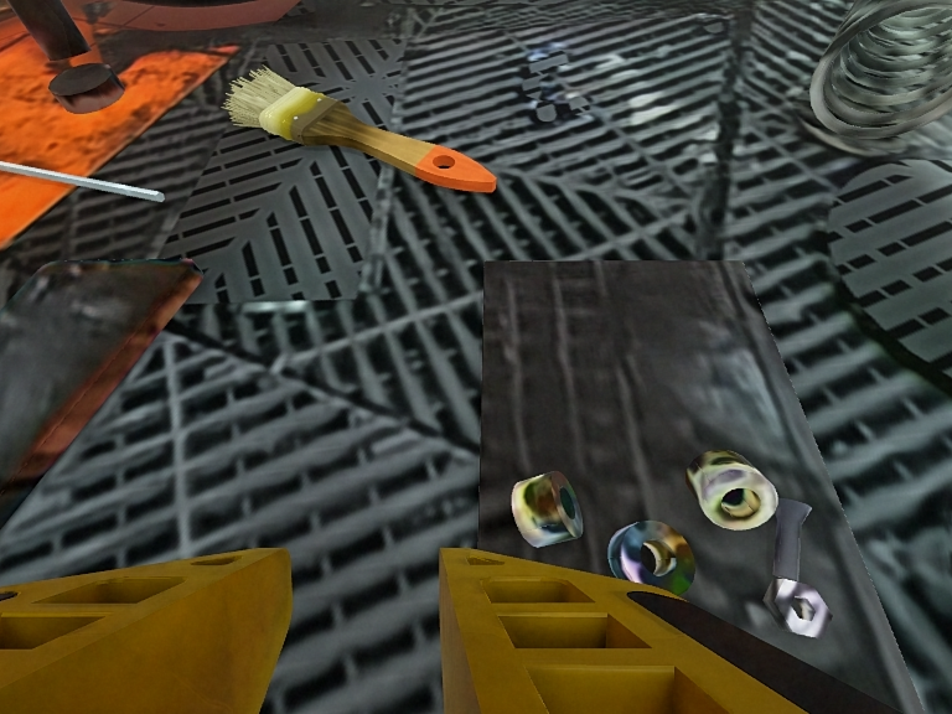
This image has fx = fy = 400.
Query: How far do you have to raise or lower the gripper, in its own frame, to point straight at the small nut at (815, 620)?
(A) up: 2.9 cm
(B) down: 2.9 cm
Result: B
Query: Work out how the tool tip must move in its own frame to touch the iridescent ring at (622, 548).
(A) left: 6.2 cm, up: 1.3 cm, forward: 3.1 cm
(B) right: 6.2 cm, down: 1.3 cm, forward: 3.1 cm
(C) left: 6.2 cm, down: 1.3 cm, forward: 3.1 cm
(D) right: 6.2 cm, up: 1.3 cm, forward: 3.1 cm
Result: B
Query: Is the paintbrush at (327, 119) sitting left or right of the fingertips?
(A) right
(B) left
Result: B
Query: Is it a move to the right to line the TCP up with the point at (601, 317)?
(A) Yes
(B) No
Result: A
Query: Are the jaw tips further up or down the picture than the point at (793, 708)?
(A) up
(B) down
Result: A
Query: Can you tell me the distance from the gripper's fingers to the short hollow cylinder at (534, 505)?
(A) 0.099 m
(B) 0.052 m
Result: B
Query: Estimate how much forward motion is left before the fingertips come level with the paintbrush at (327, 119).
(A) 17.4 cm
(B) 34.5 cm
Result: A
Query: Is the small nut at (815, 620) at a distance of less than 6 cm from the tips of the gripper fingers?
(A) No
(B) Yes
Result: A
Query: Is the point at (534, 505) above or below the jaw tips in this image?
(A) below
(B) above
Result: B
